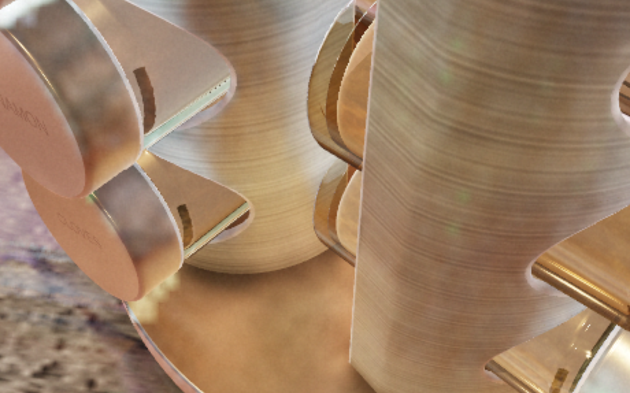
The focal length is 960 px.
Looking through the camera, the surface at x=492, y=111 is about 13 cm away.
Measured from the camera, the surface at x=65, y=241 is 24 cm away.
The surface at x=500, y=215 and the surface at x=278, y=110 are 7 cm apart.
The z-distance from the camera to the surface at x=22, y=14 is 16 cm.
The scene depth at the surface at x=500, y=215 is 15 cm.
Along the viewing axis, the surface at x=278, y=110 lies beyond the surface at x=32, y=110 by 3 cm.
